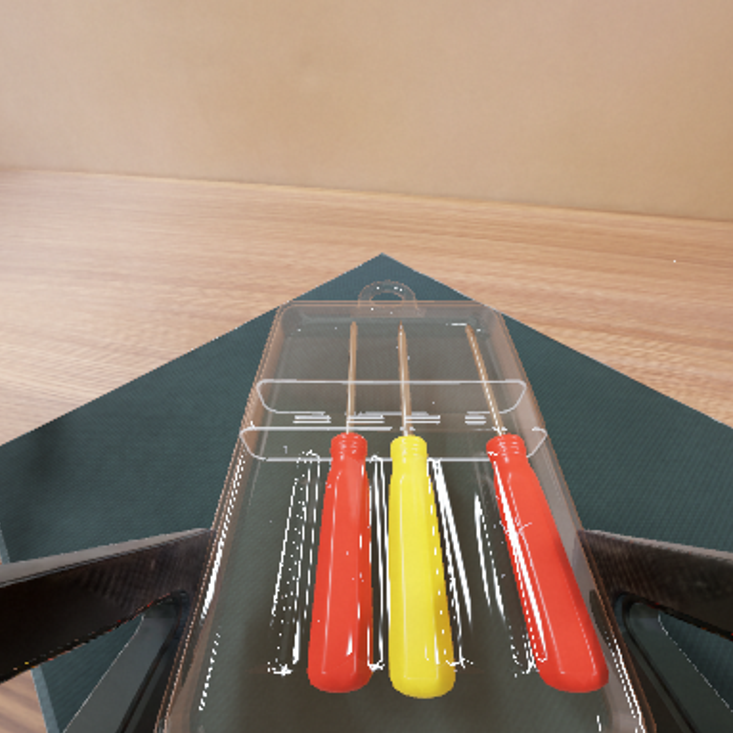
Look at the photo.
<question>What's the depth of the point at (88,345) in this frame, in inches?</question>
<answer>The camera is 11 inches from the point at (88,345).</answer>
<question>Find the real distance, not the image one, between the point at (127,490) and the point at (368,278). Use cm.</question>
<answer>About 13 centimeters, straight-line.</answer>
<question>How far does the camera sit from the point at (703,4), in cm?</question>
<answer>Looks like 32 centimeters.</answer>
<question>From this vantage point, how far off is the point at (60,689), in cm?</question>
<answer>Roughly 6 centimeters from the viewpoint.</answer>
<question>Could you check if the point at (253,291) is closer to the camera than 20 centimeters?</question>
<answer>Nope</answer>
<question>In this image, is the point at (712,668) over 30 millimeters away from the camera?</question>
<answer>Yep</answer>
